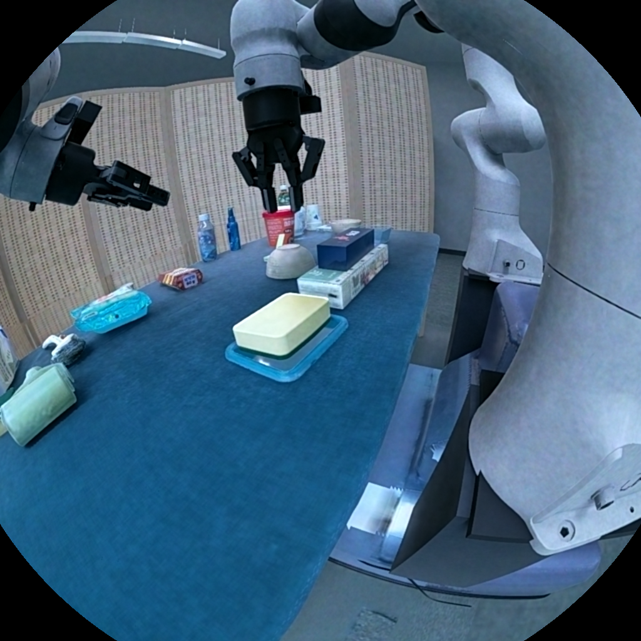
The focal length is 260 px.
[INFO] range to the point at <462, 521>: 121 mm
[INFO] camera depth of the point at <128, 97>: 710 mm
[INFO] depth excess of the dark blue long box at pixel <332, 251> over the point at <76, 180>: 236 mm
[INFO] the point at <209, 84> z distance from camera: 935 mm
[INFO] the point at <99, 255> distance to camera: 894 mm
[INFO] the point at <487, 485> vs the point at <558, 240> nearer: The point at <558, 240>
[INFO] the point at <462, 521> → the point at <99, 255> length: 1442 mm
